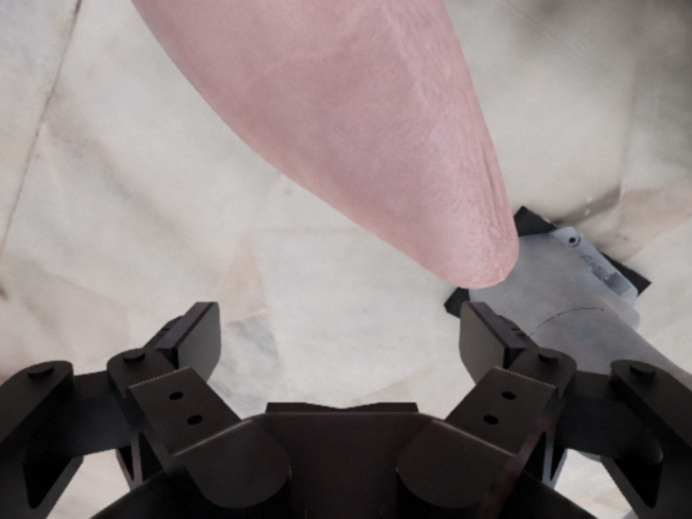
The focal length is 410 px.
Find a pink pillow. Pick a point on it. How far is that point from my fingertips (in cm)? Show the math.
Where the fingertips would meet: at (340, 320), depth ≈ 15.1 cm
Pink pillow: at (376, 25), depth ≈ 16.7 cm
Forward = object depth - fingertip depth = 16.7 - 15.1 = 1.6 cm
Right of the fingertips ≈ 1.5 cm
Down from the fingertips ≈ -11.8 cm
Straight-line distance = sqrt(forward^2 + right^2 + down^2) = sqrt(1.6^2 + 1.5^2 + (-11.8)^2) = 12.0 cm
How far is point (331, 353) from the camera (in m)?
0.610
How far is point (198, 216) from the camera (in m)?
0.526
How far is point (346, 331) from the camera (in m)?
0.593
